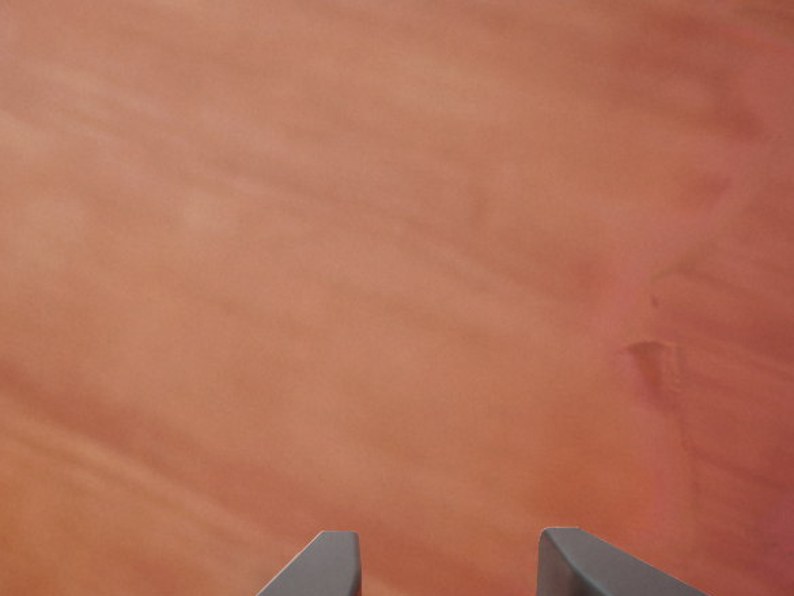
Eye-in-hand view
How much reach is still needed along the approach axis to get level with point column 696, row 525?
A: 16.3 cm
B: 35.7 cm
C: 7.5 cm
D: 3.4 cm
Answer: C
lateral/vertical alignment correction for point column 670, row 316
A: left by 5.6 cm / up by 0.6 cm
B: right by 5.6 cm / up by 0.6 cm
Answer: B
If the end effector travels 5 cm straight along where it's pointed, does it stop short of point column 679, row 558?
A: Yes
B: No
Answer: A
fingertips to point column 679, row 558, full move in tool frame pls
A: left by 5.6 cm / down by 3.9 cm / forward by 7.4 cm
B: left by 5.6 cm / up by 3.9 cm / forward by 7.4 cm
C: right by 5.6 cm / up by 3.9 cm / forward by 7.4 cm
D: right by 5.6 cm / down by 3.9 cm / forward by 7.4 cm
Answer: D
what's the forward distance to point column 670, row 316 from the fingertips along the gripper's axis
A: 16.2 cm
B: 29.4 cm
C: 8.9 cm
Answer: C
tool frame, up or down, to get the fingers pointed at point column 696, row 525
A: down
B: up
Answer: A
